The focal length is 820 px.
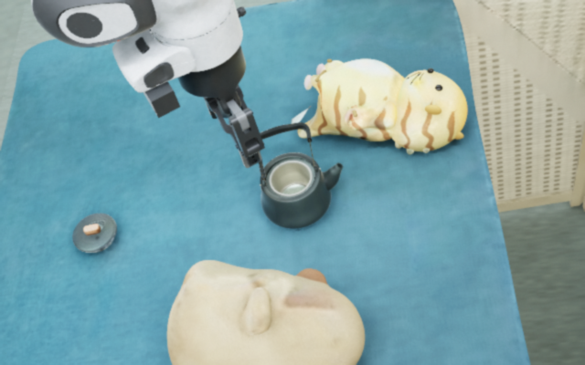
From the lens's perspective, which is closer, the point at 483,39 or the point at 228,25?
the point at 228,25

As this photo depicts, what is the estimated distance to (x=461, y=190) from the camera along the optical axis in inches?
42.36

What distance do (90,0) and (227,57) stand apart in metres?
0.15

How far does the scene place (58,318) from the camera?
1063 mm

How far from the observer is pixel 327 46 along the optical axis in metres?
1.27

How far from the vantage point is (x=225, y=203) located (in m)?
1.13

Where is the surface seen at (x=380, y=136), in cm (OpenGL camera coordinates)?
(11.9, 6.2, -109.9)

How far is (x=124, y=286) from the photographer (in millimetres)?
1075

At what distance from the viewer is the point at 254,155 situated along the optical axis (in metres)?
0.93

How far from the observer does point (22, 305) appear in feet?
3.56

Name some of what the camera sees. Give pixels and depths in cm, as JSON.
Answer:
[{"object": "yellow plush toy", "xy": [379, 90], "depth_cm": 106.8}, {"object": "black kettle", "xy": [318, 199], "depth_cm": 105.8}, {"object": "kettle lid", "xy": [90, 228], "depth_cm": 110.9}]

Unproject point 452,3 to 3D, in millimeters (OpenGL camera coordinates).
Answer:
(251, 282, -1284)

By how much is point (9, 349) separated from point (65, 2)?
0.52 metres

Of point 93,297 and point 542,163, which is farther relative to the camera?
point 542,163

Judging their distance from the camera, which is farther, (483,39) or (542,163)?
(542,163)

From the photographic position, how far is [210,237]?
109.8cm

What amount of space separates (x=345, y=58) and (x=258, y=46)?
145 millimetres

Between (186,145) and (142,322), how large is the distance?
28.5cm
